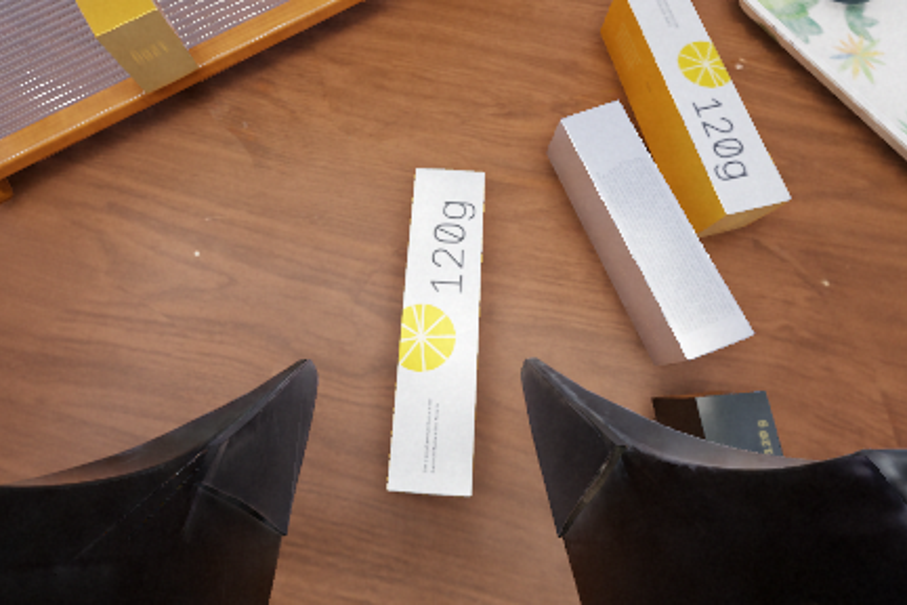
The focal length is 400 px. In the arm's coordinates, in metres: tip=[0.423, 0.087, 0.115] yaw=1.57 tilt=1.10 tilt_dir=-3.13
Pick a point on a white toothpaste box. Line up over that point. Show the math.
White toothpaste box: at (446, 307)
Going straight down, the gripper lands at: (420, 372)
Gap right in the picture ≈ 0.016 m
Gap up in the picture ≈ 0.035 m
Picture right, in the arm's axes = (cos(yaw), sin(yaw)) = (cos(1.57), sin(1.57)) = (0.001, 1.000)
Picture up, in the arm's axes = (-sin(yaw), cos(yaw)) = (-1.000, 0.001)
Move = gap right × picture right + gap up × picture up = 0.016 × (0.001, 1.000) + 0.035 × (-1.000, 0.001) = (-0.035, 0.016) m
Target = tip + move = (0.423, 0.087) + (-0.035, 0.016) = (0.388, 0.103) m
Length of the move = √((-0.035)² + 0.016²) = 0.038 m
Lined up already (within 0.02 m)? 0.038 ≥ 0.02, so no
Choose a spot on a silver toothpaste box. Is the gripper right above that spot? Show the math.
Silver toothpaste box: at (685, 322)
Going straight down, the gripper lands at: (420, 372)
Gap right in the picture ≈ 0.151 m
Gap up in the picture ≈ 0.023 m
Picture right, in the arm's axes = (cos(yaw), sin(yaw)) = (cos(1.57), sin(1.57)) = (0.001, 1.000)
Picture up, in the arm's axes = (-sin(yaw), cos(yaw)) = (-1.000, 0.001)
Move = gap right × picture right + gap up × picture up = 0.151 × (0.001, 1.000) + 0.023 × (-1.000, 0.001) = (-0.023, 0.151) m
Target = tip + move = (0.423, 0.087) + (-0.023, 0.151) = (0.400, 0.238) m
Length of the move = √((-0.023)² + 0.151²) = 0.153 m
Lined up (within 0.02 m)? 0.153 ≥ 0.02, so no
